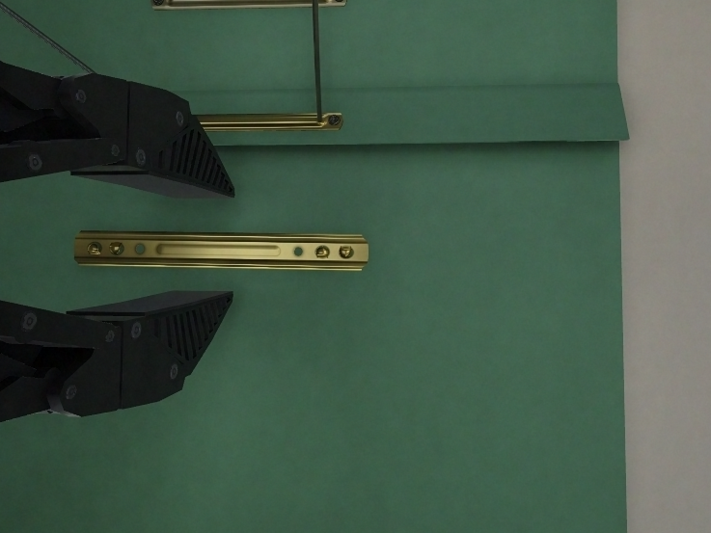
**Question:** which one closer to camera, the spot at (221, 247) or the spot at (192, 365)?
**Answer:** spot at (192, 365)

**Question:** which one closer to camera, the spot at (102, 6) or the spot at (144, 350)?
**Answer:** spot at (144, 350)

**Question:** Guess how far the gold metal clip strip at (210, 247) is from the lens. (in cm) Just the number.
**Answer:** 23.1

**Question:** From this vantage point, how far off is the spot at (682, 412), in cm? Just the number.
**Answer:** 20.9

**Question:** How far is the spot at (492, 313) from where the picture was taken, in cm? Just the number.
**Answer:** 21.6

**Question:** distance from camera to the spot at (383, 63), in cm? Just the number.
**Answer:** 21.7

